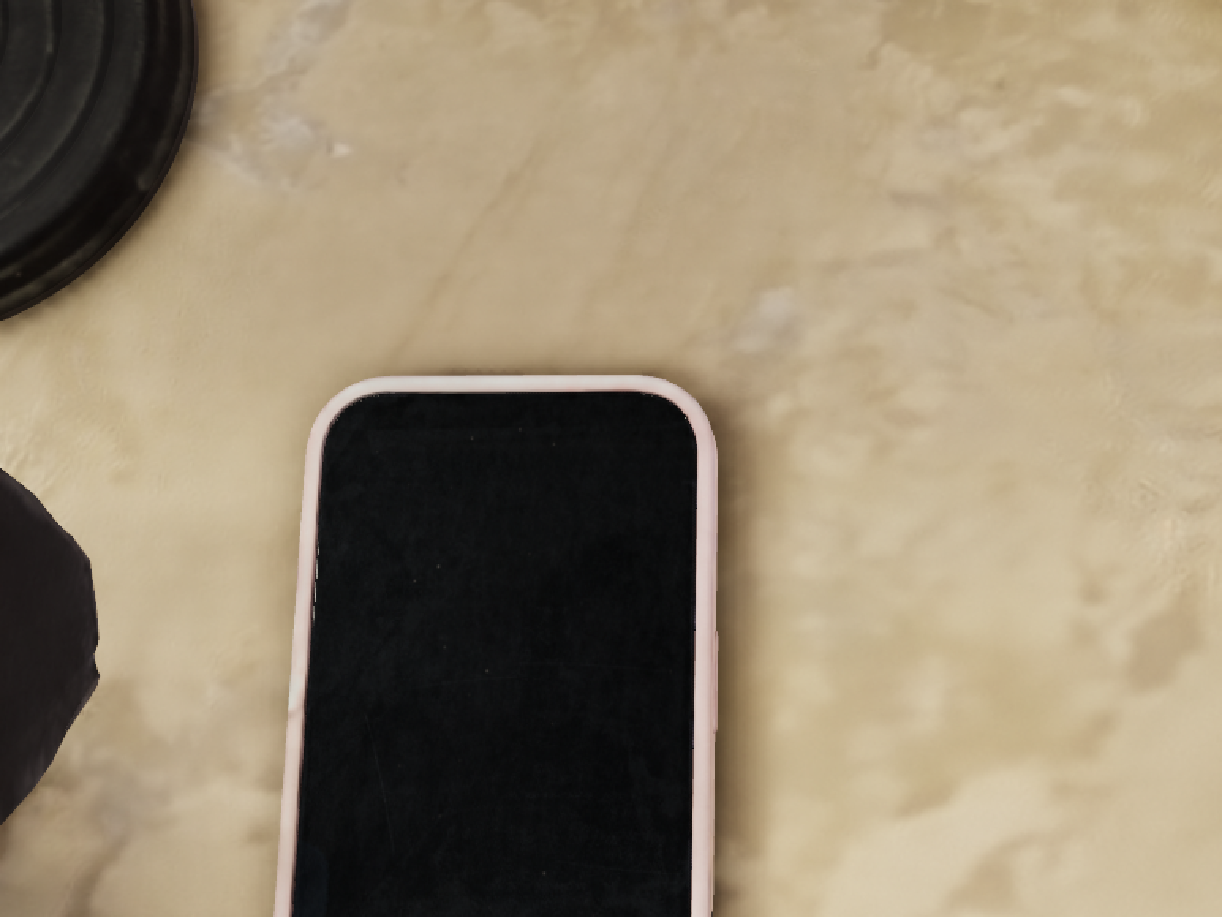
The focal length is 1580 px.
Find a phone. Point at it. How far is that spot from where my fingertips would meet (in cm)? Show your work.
Where the fingertips would meet: at (745, 463), depth ≈ 10.6 cm
Phone: at (414, 827), depth ≈ 27.6 cm
Forward = object depth - fingertip depth = 27.6 - 10.6 = 17.0 cm
Right of the fingertips ≈ -6.5 cm
Down from the fingertips ≈ 7.4 cm
Distance = √(forward² + right² + down²) = √(17.0² + (-6.5)² + 7.4²) = 19.6 cm
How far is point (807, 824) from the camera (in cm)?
28.9
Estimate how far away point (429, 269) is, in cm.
31.4
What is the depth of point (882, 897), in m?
0.286
